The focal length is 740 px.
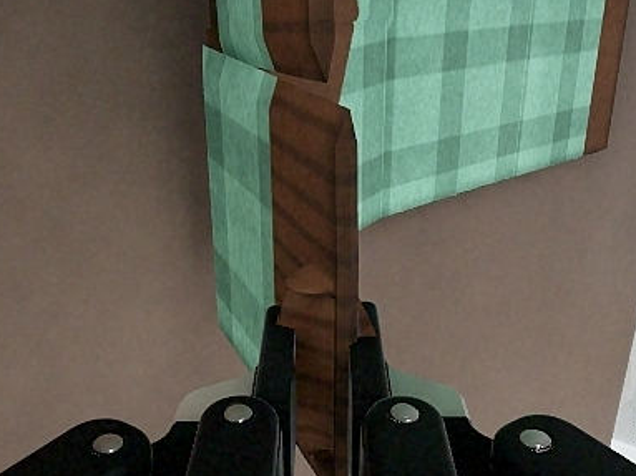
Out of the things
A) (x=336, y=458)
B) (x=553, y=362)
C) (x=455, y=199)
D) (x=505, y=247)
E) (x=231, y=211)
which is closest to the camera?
(x=336, y=458)

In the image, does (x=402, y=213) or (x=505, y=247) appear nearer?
(x=402, y=213)

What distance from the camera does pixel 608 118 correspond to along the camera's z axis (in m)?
0.377

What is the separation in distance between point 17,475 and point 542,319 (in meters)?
0.340

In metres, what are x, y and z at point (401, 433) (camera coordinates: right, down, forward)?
(0.012, 0.028, 0.106)

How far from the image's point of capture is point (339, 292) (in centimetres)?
13.0

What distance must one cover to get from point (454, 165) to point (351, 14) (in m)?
0.090

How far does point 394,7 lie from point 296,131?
138mm

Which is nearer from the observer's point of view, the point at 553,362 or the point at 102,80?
the point at 102,80

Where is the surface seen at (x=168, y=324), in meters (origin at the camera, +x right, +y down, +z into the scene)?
(-0.047, 0.028, 0.235)

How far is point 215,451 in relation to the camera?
0.335ft

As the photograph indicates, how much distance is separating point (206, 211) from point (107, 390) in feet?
0.206

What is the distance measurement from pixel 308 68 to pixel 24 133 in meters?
0.098

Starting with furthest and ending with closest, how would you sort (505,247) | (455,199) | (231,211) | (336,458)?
(505,247) > (455,199) > (231,211) > (336,458)

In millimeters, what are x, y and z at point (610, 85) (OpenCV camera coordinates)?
(144, -75, 369)

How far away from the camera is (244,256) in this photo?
0.588 ft

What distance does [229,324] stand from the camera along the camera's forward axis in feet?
0.665

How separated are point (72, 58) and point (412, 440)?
139mm

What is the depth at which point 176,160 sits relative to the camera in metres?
0.221

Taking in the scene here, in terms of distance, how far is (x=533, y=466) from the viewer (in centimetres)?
10.0

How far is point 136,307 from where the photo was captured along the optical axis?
0.739 ft

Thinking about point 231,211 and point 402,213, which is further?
point 402,213

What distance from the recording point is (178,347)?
0.240 m
